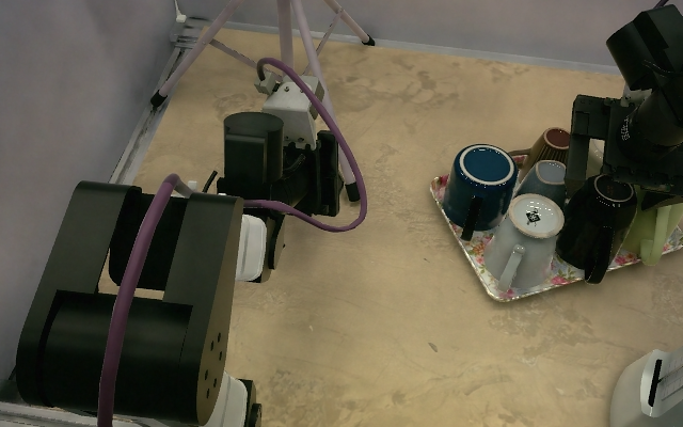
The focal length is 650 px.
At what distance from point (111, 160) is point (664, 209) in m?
0.775

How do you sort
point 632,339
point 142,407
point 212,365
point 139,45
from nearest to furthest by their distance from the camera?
point 142,407 → point 212,365 → point 632,339 → point 139,45

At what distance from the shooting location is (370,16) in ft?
3.708

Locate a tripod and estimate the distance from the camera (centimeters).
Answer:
(307, 42), 85.6 centimeters

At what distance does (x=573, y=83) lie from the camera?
1.084 meters

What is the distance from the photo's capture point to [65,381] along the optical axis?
31.6 centimetres

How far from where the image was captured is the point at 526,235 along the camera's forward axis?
0.775 meters

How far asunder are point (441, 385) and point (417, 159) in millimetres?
354

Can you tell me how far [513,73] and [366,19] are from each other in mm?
271

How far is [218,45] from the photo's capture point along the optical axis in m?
0.962

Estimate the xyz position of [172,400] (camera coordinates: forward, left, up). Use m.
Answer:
(0.316, 0.083, -0.091)

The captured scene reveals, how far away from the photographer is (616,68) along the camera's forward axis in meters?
1.135

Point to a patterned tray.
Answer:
(439, 184)

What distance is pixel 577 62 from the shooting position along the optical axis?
1.143 meters

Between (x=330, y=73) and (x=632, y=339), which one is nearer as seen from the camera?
(x=632, y=339)

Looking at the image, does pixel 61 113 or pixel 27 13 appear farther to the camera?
pixel 61 113

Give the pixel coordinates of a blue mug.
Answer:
(488, 188)

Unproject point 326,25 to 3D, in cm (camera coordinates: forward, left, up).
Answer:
(115.7, 2.8, 33.7)

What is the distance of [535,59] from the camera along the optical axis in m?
1.144

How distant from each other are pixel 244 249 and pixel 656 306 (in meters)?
0.578
